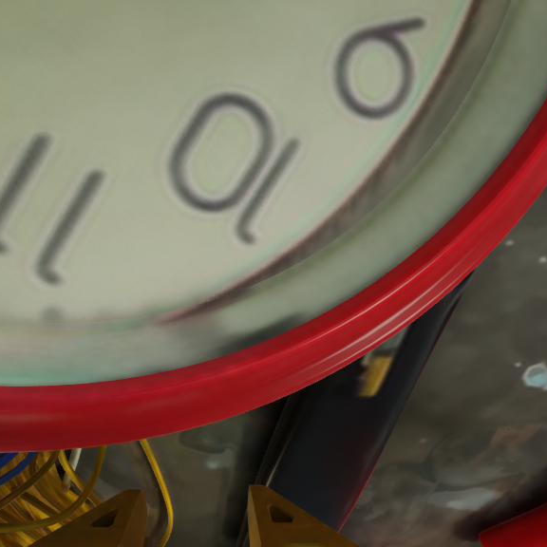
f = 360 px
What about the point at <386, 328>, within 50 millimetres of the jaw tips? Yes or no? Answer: No
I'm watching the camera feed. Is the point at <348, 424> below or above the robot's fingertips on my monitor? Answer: Above
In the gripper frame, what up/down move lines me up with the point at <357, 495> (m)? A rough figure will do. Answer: 0.05 metres down
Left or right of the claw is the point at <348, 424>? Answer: Right
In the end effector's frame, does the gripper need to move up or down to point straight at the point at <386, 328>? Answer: Up
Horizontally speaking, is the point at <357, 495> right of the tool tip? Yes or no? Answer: Yes
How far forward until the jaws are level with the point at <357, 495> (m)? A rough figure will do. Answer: 0.04 metres
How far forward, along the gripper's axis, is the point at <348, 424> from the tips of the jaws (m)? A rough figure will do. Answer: 0.04 metres
